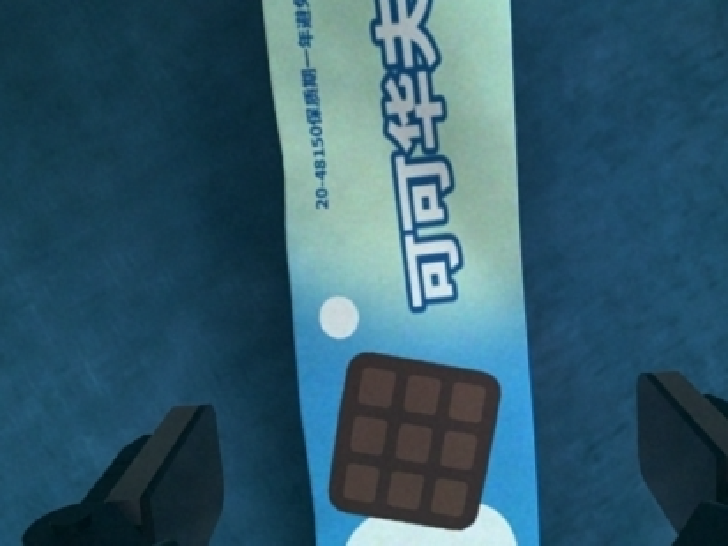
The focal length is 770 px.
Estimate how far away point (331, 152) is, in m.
0.170
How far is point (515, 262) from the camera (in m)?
0.175
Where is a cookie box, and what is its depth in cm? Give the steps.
Location: (359, 124)
Edges: (286, 245), (520, 231)
Apparent size = sqrt((520 - 286)**2 + (245 - 231)**2) = 234 px
Physical size ~ 5.3 cm
Distance from the camera = focal length * physical size / apparent size = 770 * 5.3 / 234 = 17.4 cm
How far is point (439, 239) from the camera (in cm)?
17.3
